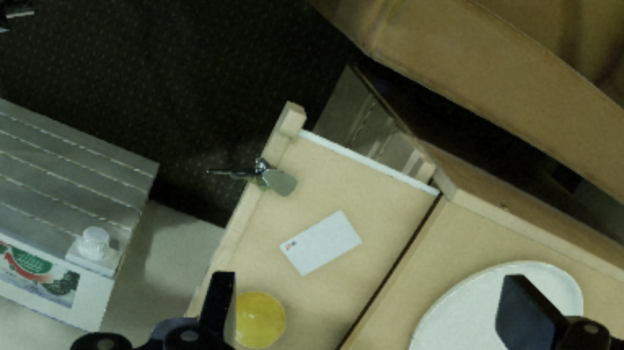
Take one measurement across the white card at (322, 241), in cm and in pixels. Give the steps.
Physical size ≈ 8.6 cm
Edge pixels: (290, 261), (351, 225)
Apparent size = √((351 − 290)² + (261 − 225)²) = 71 px
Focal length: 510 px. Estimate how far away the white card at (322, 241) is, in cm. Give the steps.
Distance = focal length × physical size / apparent size = 510 × 8.6 / 71 = 61.8 cm
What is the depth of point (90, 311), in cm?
73.5
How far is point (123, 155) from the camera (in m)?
1.06
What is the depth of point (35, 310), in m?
0.73
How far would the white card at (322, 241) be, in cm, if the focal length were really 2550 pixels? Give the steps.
Distance = focal length × physical size / apparent size = 2550 × 8.6 / 71 = 308.9 cm
